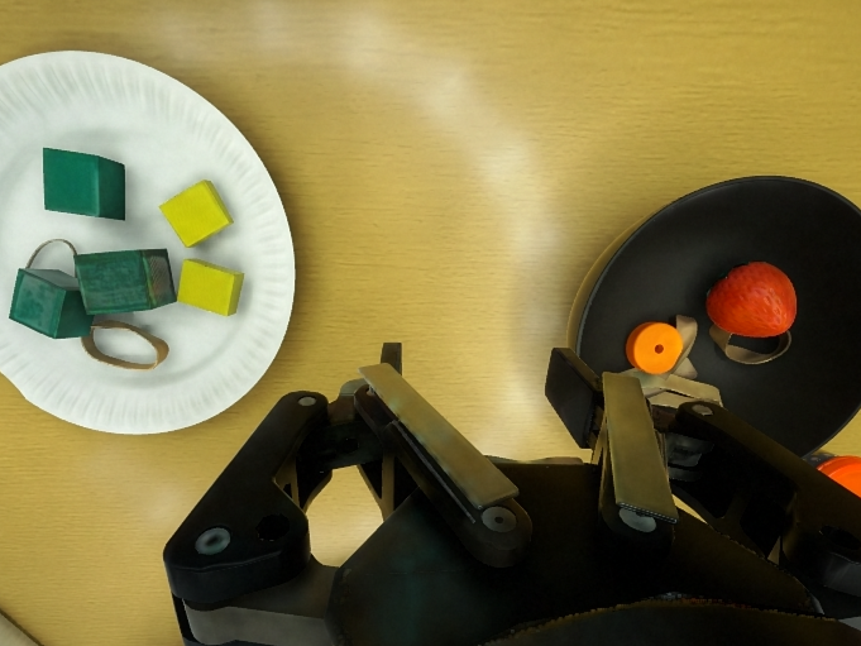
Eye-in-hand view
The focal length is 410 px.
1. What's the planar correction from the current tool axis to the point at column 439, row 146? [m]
Left 0.005 m; up 0.087 m.
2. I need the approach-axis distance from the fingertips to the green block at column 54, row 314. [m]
0.081 m.
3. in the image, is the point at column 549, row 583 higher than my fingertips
No.
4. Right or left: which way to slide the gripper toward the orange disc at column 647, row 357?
Right.
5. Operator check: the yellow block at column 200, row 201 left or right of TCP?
Left.
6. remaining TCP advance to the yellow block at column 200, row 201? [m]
0.112 m.
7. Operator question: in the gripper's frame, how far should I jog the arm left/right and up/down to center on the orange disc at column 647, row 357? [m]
Right 0.134 m; down 0.041 m.
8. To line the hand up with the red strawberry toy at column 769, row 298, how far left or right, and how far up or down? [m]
Right 0.180 m; up 0.006 m.
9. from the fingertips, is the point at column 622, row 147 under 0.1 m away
No.
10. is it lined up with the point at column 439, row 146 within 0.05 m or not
No.
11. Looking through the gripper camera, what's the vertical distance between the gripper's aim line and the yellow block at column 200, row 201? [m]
Up 0.056 m.
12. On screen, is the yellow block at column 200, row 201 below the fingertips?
No.
